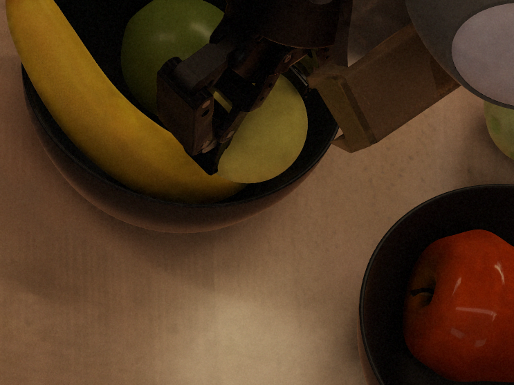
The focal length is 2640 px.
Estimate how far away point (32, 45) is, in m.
1.329
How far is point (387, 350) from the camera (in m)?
1.348
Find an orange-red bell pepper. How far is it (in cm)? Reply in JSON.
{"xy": [452, 287], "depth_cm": 130.4}
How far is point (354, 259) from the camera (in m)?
1.392
